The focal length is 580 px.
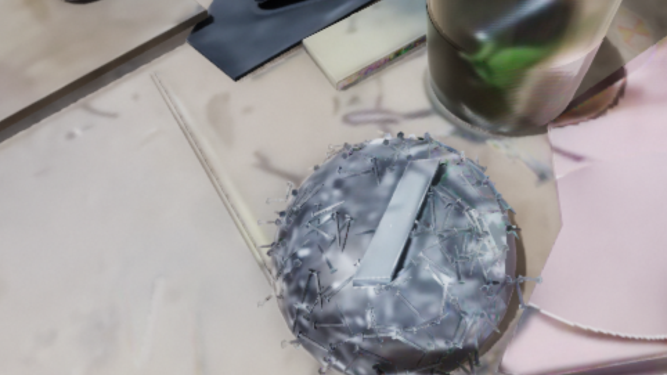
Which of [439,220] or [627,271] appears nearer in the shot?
[439,220]

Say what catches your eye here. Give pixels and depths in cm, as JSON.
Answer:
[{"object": "pale rectangular block", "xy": [353, 40], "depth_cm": 25.7}]

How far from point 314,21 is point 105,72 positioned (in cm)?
9.3

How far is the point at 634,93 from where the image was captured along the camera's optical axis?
250mm

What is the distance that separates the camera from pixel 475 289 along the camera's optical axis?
178 millimetres

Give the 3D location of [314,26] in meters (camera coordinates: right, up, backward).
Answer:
(-0.008, 0.074, -0.267)

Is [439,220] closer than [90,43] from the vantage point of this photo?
Yes

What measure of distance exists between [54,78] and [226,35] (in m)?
0.073

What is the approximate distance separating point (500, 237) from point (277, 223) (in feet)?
0.250

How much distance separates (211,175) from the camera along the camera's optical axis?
225 millimetres

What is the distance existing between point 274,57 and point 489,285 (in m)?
0.141

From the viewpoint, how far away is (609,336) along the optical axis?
7.54 inches

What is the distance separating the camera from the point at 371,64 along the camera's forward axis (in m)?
0.253

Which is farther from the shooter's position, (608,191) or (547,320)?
(608,191)

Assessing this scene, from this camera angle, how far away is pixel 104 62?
0.245 m

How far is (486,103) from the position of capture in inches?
8.76

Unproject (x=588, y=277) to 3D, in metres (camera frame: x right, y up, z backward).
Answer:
(0.092, -0.032, -0.203)

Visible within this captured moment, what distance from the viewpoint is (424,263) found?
0.580ft
